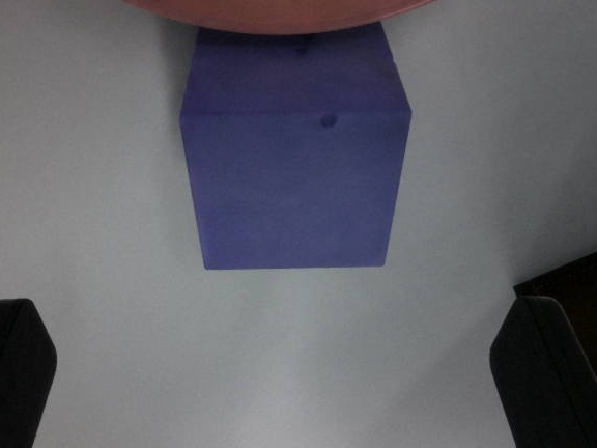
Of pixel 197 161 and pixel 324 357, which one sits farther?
pixel 324 357

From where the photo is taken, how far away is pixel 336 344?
31.4cm

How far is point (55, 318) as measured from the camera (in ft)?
0.944

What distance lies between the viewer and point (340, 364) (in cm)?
32.9

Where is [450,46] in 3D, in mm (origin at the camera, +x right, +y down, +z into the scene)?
(52, -61, 189)

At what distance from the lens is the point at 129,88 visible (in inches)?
7.61

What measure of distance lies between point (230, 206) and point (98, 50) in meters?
0.078

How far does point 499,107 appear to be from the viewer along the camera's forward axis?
20.7 centimetres

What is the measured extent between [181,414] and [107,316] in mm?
116

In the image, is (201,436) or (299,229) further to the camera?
(201,436)

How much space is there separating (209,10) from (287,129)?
0.140ft

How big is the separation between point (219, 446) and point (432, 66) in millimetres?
325

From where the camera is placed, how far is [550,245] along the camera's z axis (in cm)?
26.2

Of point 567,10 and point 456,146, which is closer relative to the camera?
point 567,10

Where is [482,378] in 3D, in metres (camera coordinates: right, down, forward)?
(0.114, 0.096, 0.346)

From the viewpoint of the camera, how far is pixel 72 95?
194 millimetres

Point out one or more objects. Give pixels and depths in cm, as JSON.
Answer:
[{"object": "cube", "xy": [327, 167], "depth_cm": 14.7}]

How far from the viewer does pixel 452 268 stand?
0.887 feet
